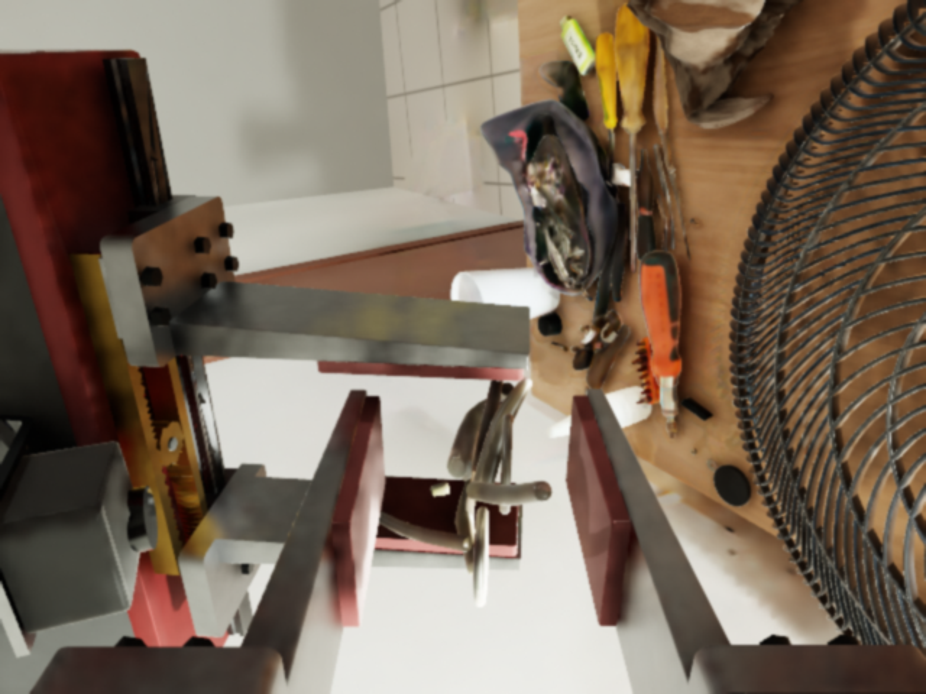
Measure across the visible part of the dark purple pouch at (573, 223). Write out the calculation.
True size ~ 24.0 cm
Edges: (529, 104), (606, 312)
Size in the image = sqrt((606 - 529)**2 + (312 - 104)**2) = 222 px
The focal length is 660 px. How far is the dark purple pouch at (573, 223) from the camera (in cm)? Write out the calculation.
Distance = focal length * true size / size in the image = 660 * 24.0 / 222 = 71.4 cm
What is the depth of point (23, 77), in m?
0.108
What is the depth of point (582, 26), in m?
0.655
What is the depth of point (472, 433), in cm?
13.9
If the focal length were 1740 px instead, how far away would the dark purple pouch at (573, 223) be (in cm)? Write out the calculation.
Distance = focal length * true size / size in the image = 1740 * 24.0 / 222 = 188.1 cm
